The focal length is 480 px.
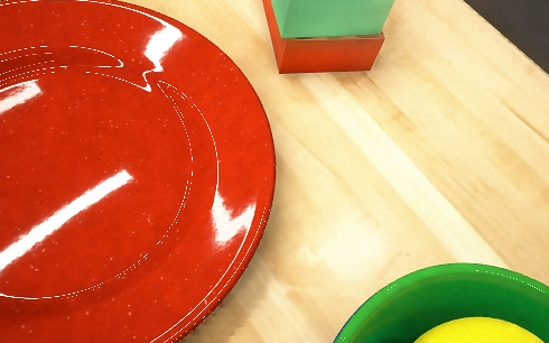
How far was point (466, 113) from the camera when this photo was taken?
369 mm

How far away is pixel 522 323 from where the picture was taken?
0.565ft

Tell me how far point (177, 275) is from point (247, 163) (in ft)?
0.255

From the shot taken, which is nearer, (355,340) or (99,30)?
(355,340)

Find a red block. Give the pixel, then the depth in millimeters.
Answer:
[304,52], 342 millimeters

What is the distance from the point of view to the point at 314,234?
0.300 metres

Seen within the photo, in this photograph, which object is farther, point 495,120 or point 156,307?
point 495,120

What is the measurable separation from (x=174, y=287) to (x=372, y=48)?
220 mm

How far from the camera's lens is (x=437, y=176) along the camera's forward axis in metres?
0.336

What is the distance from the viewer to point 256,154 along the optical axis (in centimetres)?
29.4

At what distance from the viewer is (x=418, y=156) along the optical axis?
342 millimetres

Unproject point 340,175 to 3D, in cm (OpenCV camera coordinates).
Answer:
(4.4, 0.3, 32.4)

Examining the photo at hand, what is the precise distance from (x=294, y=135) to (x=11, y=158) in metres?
0.178

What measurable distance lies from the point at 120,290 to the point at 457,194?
0.740 feet

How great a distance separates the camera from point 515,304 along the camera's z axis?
168mm

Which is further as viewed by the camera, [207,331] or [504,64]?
[504,64]

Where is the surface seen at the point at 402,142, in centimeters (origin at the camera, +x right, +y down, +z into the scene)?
(9.3, -2.1, 34.6)

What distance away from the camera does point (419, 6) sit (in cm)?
42.6
